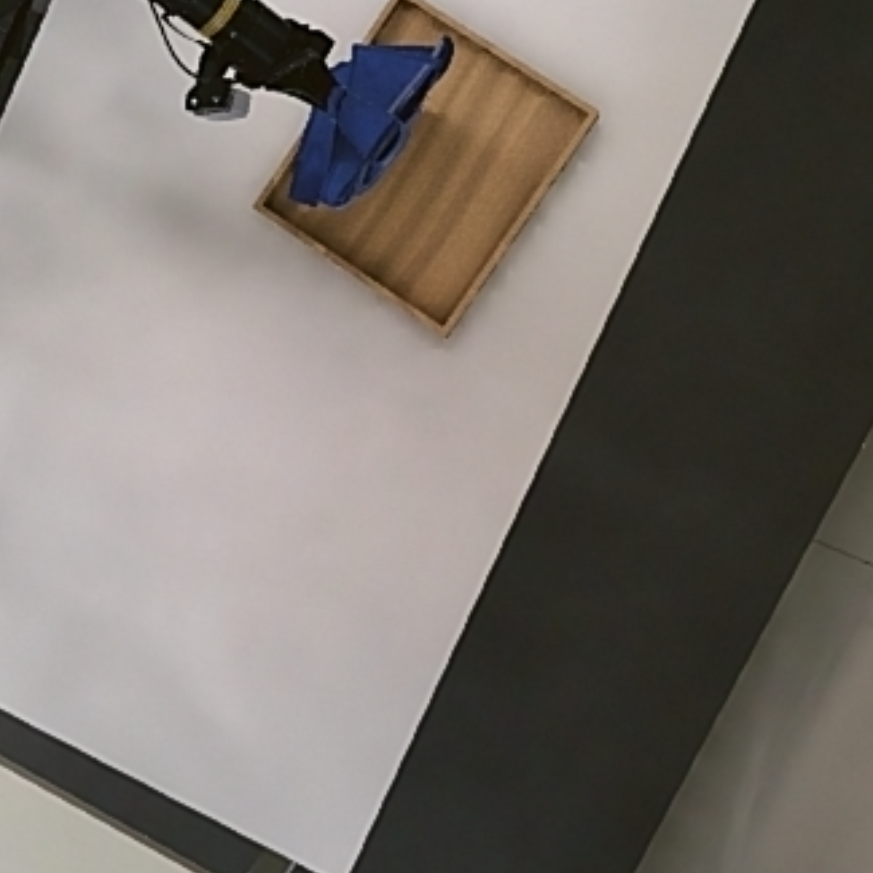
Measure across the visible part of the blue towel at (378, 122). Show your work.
Actual span ≈ 8.6 cm
Opposite edges: (330, 96), (407, 138)
Span in pixels = √((407 − 330)² + (138 − 96)²) = 88 px
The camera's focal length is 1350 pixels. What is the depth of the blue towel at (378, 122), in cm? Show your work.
Distance = focal length × actual span ÷ span in pixels = 1350 × 8.6 ÷ 88 = 131.9 cm
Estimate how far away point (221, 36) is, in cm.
121.1
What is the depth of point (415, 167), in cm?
148.5
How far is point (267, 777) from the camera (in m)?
1.51
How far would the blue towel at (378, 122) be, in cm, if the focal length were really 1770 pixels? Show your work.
Distance = focal length × actual span ÷ span in pixels = 1770 × 8.6 ÷ 88 = 173.0 cm
